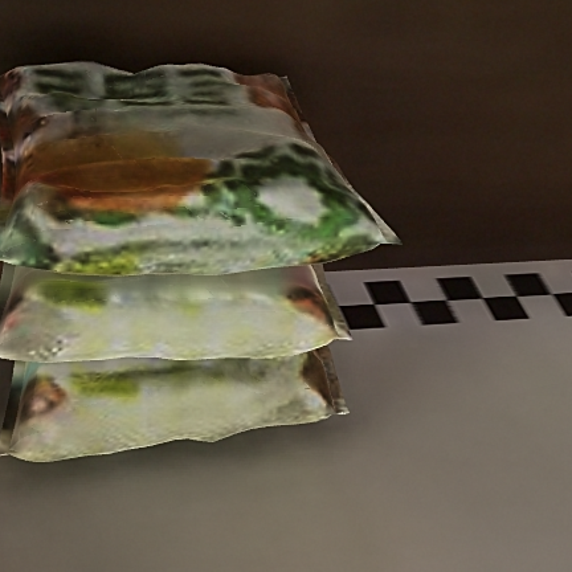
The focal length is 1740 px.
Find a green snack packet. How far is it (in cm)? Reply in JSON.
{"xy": [88, 195], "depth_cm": 46.9}
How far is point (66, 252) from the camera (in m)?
0.465
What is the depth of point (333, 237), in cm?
49.1
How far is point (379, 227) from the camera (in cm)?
50.1
